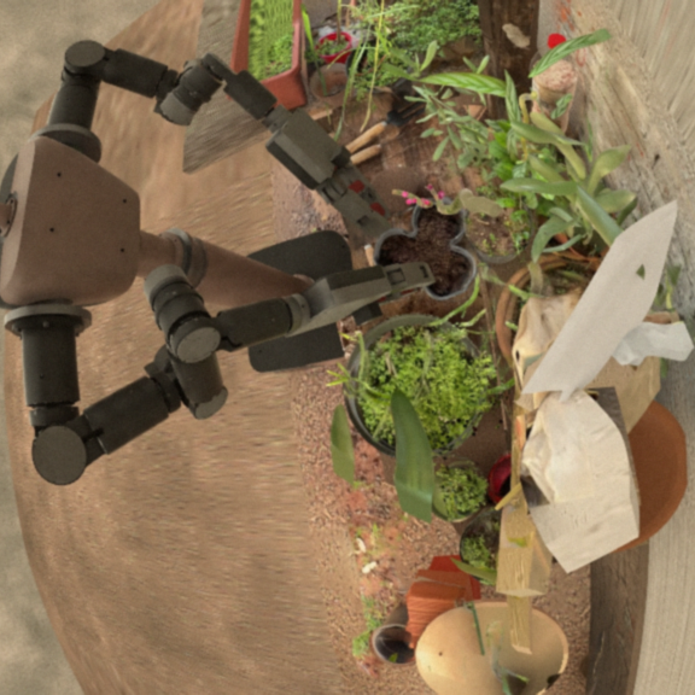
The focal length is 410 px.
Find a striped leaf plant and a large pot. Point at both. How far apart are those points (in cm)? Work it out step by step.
Striped leaf plant: pixel (510, 99), depth ≈ 51.0 cm
Large pot: pixel (412, 357), depth ≈ 73.8 cm
Offset across the image ≈ 41.6 cm
Depth offset = 73.8 − 51.0 = 22.8 cm
Distance = √(offset across the image² + depth offset²) = √(41.6² + 22.8²) = 47.4 cm
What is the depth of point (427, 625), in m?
1.080
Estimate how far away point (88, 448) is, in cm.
49.8
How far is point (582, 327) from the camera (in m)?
0.312
